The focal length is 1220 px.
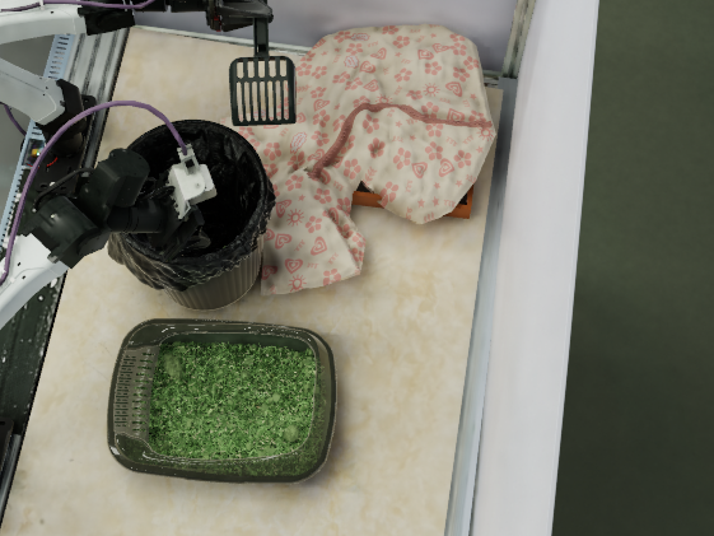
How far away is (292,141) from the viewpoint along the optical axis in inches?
84.81

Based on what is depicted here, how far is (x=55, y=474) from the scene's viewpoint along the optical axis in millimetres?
1971

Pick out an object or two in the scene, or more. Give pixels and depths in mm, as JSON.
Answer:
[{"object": "litter box", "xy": [155, 332], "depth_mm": 1985}, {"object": "slotted litter scoop", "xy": [264, 40], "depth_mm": 1850}]

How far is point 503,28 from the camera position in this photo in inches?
86.92

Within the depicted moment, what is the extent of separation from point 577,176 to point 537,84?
674mm

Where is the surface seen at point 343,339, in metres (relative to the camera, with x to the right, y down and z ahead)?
(-0.024, 0.121, 2.066)

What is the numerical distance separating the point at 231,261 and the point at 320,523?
44.8cm

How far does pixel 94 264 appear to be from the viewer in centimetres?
211.7

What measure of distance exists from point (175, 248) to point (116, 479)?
1.528 feet

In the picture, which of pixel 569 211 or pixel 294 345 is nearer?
pixel 569 211

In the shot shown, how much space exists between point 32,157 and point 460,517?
1000mm

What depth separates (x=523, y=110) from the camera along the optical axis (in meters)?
2.001

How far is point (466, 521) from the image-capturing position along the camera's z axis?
6.418 ft

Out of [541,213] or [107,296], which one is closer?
[541,213]

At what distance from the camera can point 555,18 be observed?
5.314ft

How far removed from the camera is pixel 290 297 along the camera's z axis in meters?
2.096

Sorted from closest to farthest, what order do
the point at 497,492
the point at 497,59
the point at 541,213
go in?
the point at 541,213 → the point at 497,492 → the point at 497,59

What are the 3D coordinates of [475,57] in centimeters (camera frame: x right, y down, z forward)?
(21.3, -37.8, 219.6)
